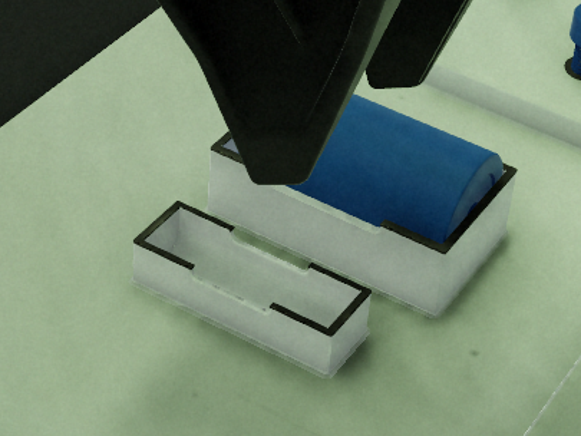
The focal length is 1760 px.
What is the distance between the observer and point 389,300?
425mm

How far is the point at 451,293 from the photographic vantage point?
0.426 metres

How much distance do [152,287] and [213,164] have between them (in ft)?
0.117

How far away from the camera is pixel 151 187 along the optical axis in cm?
45.1

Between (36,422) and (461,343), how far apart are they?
3.95 inches

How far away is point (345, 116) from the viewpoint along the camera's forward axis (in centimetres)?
42.5

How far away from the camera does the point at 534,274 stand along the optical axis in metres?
0.436

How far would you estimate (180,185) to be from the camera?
452 mm

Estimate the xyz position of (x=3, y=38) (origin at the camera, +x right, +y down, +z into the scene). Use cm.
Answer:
(-8.2, -5.2, 50.9)

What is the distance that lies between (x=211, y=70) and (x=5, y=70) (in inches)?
7.32

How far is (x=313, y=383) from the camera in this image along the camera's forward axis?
0.402m

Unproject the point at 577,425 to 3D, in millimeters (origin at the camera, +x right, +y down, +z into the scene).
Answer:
(62, 45, 379)

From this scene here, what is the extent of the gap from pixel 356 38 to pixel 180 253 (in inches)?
5.59

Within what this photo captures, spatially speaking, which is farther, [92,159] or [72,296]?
[92,159]

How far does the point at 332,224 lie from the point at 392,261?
0.017 metres

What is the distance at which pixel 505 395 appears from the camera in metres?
0.403

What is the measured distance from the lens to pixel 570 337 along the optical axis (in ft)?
1.375

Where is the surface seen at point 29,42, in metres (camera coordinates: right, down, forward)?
(-0.075, -0.050, 0.508)

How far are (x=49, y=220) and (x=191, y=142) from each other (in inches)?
1.88
